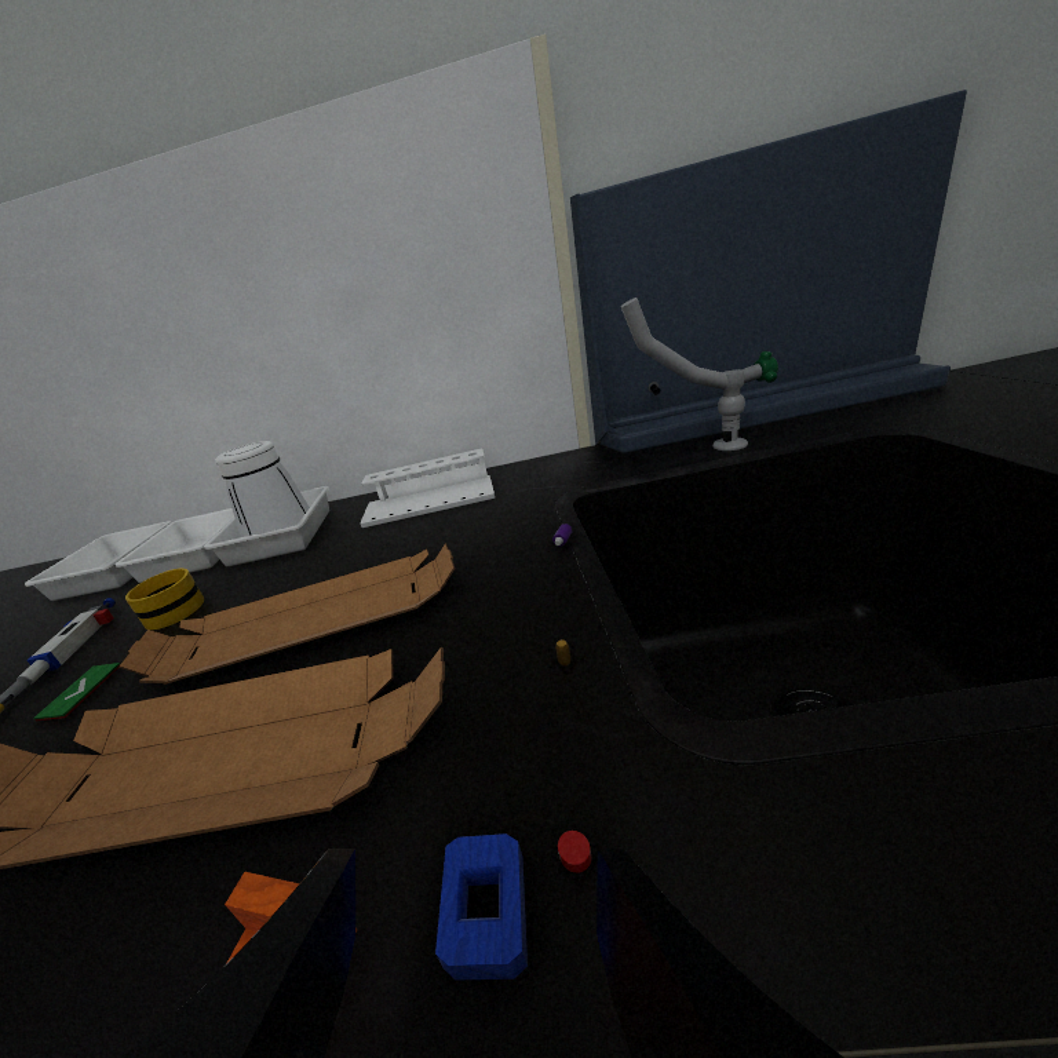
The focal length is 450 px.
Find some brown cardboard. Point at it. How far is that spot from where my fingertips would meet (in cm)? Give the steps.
Where the fingertips would meet: at (476, 891), depth ≈ 10.2 cm
Brown cardboard: at (239, 641), depth ≈ 54.7 cm
Forward = object depth − fingertip depth = 54.7 − 10.2 = 44.5 cm
Right of the fingertips ≈ -28.2 cm
Down from the fingertips ≈ 5.4 cm
Distance = √(forward² + right² + down²) = √(44.5² + (-28.2)² + 5.4²) = 53.0 cm
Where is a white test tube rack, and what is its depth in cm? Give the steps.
Location: (453, 489)
Edges: (379, 498), (487, 473)
Span in pixels = √((487 − 379)² + (498 − 473)²) = 111 px
Real span ≈ 21.3 cm
Distance = focal length × real span / span in pixels = 450 × 21.3 / 111 = 86.4 cm
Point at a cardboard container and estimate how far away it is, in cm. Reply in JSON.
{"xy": [243, 752], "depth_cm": 38.7}
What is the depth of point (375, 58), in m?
0.66
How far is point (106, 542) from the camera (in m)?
0.94
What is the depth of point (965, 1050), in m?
0.18
